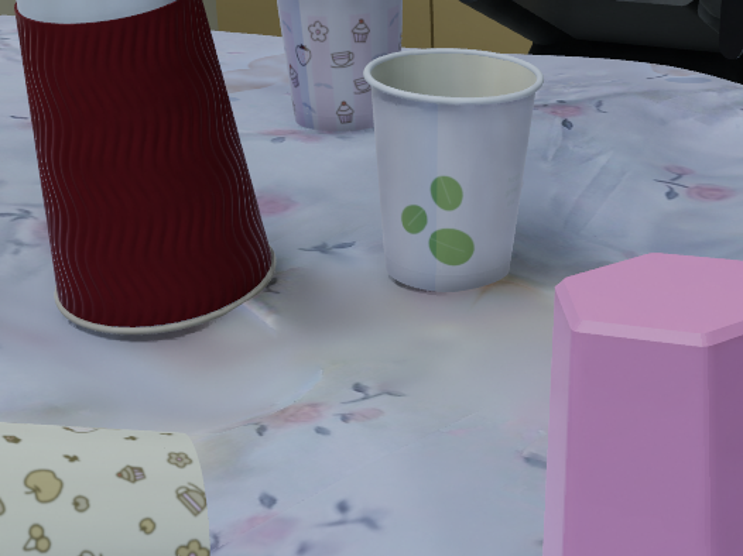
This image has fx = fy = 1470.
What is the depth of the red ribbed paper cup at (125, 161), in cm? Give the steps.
True size ~ 7.5 cm
Opposite edges: (39, 173), (241, 145)
Size in pixels = sqrt((241 - 39)**2 + (173 - 145)**2) = 204 px
Distance from the camera = focal length * true size / size in pixels = 1470 * 7.5 / 204 = 54.0 cm
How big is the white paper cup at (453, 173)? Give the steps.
True size ~ 10.1 cm
Opposite edges: (453, 47), (453, 292)
Size in pixels = 292 - 47 = 245 px
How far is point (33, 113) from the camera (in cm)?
53.5
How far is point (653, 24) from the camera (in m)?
1.07
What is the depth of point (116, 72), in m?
0.51
